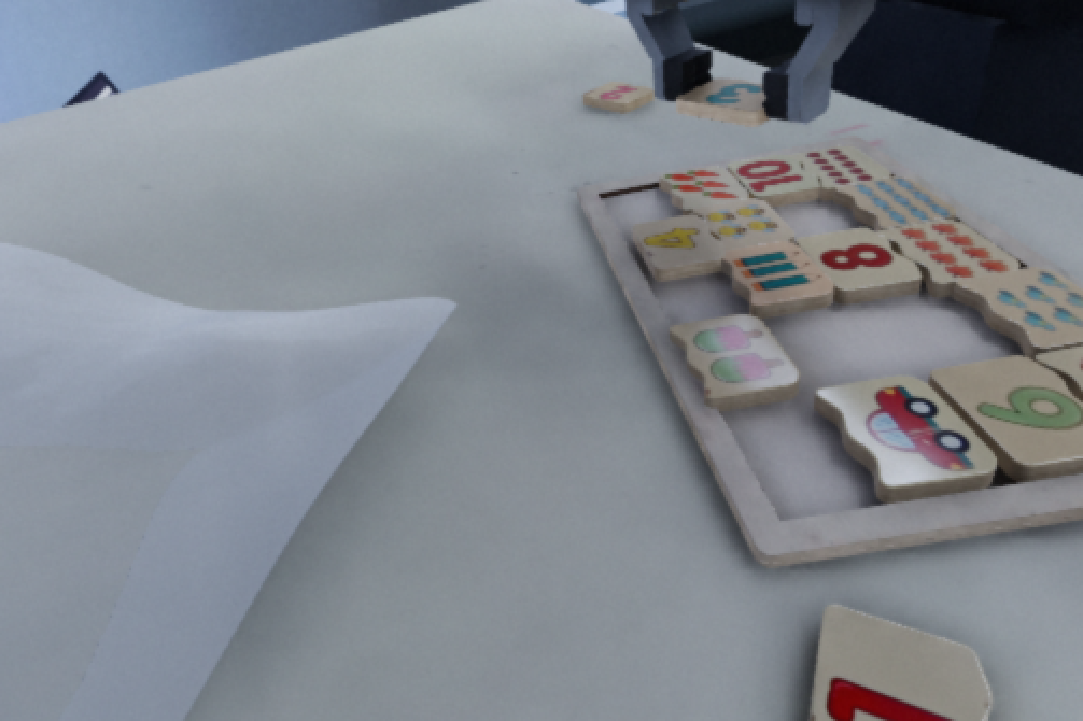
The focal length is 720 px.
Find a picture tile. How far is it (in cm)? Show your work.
Location: (765, 377)
Opposite edges: (687, 370), (785, 353)
Size in the image = sqrt((785 - 687)**2 + (370 - 353)**2) = 99 px
True size ~ 2.9 cm
Distance = focal length * true size / size in the image = 720 * 2.9 / 99 = 21.1 cm
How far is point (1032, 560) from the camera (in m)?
0.16
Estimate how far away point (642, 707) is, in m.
0.15
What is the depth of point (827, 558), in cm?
16.5
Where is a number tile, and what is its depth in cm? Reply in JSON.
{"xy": [920, 691], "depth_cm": 13.4}
